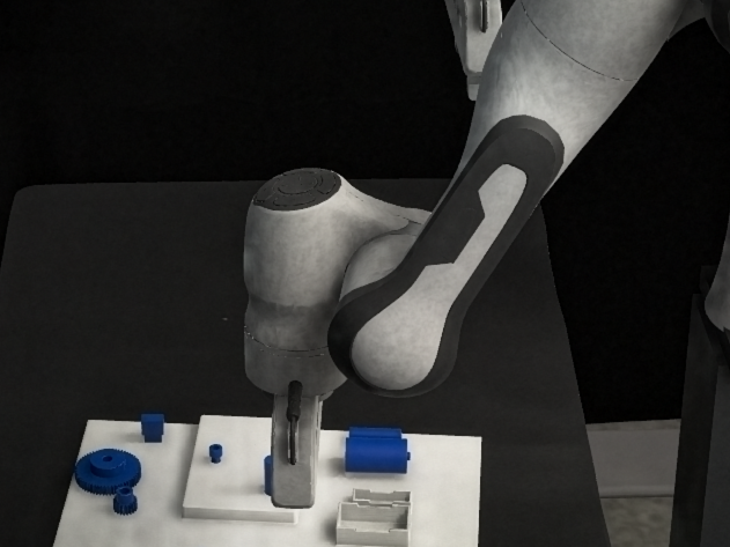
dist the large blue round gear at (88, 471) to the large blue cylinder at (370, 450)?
Around 0.27 meters.
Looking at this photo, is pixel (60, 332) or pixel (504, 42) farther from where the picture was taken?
That's pixel (60, 332).
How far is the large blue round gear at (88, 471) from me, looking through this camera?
Estimated at 2.28 meters.
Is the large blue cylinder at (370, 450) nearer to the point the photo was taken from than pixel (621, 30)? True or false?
False.
